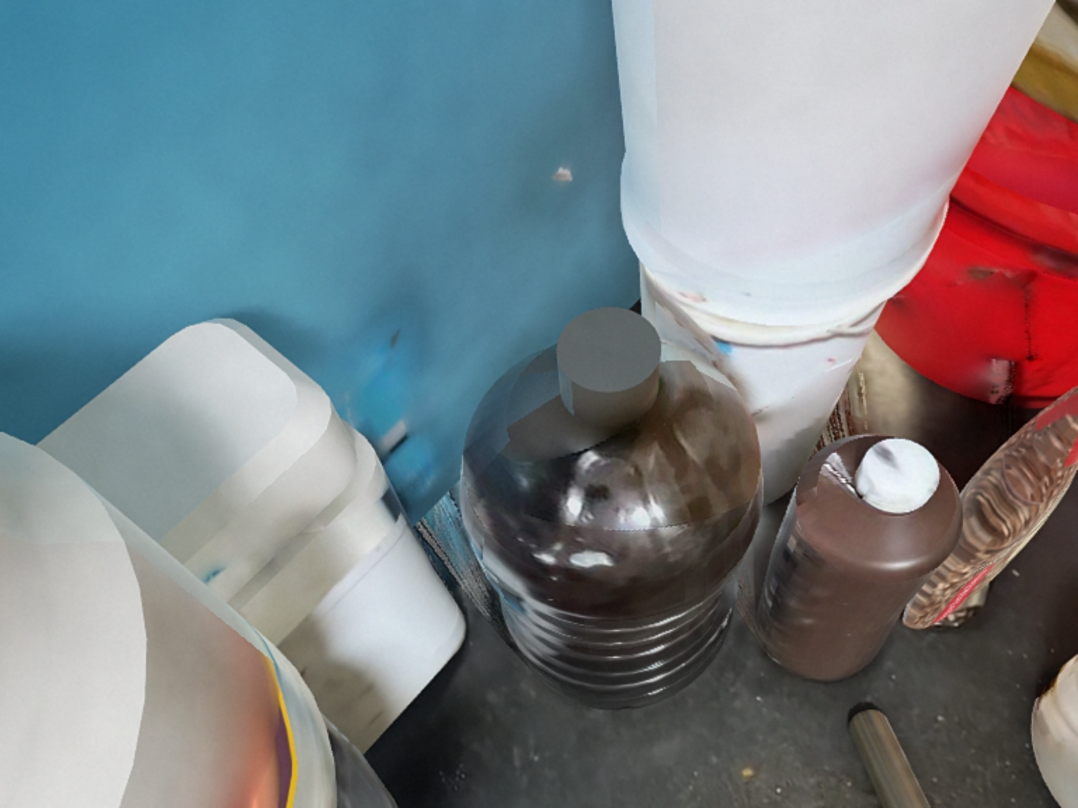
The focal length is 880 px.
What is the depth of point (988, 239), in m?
0.472
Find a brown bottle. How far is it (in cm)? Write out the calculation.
Position in the image: (835, 575)
Edge pixels: (786, 510), (909, 600)
Apparent span = √((909 - 786)² + (600 - 510)²) = 152 px
Actual span ≈ 7.3 cm
Depth = focal length · actual span / apparent span = 880 · 7.3 / 152 = 42.3 cm
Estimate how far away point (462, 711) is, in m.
0.557
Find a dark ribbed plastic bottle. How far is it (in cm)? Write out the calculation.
Position in the image: (593, 559)
Edge pixels: (466, 531), (759, 519)
Apparent span = √((759 - 466)² + (531 - 519)²) = 293 px
Actual span ≈ 13.3 cm
Depth = focal length · actual span / apparent span = 880 · 13.3 / 293 = 39.9 cm
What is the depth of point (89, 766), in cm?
16.3
